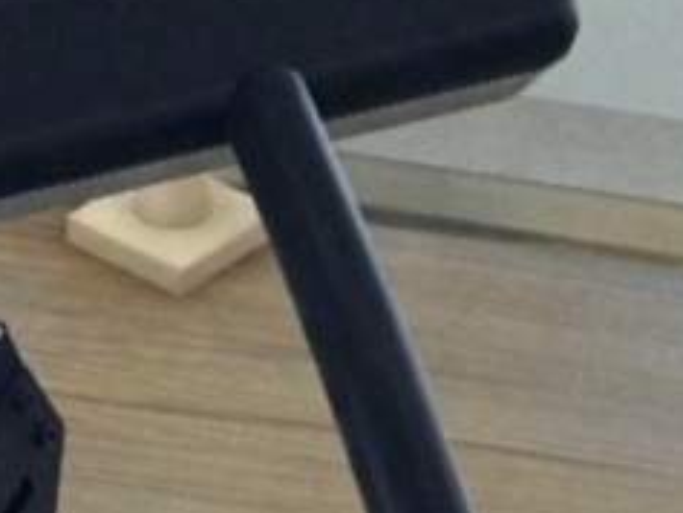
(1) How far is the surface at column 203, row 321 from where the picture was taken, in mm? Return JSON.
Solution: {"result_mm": 1070}
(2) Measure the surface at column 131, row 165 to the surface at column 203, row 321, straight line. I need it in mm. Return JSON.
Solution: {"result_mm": 604}
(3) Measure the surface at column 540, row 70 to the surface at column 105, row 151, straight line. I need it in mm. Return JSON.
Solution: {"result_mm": 62}
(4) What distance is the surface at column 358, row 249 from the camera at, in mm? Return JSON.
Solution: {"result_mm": 443}
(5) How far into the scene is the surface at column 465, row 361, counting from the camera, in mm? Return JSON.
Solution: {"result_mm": 1060}
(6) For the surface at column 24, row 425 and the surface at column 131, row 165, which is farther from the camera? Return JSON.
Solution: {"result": "surface at column 24, row 425"}
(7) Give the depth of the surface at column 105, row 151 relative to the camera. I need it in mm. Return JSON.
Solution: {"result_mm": 462}
